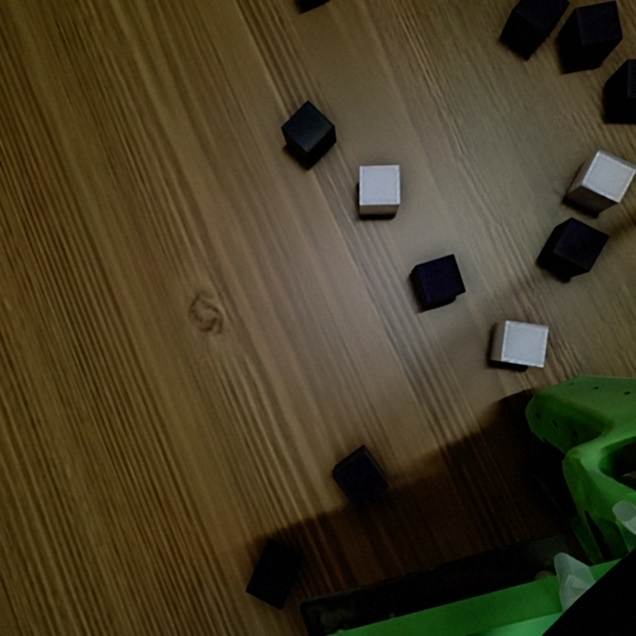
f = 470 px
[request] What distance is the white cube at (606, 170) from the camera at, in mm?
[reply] 122
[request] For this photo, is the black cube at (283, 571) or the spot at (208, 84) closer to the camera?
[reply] black cube at (283, 571)
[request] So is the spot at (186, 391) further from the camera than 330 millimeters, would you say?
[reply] no
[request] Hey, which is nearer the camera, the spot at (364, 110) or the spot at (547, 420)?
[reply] spot at (547, 420)
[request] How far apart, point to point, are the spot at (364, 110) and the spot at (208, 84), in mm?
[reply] 49
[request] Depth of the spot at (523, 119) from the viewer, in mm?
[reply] 135
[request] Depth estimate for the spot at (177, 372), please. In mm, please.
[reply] 140
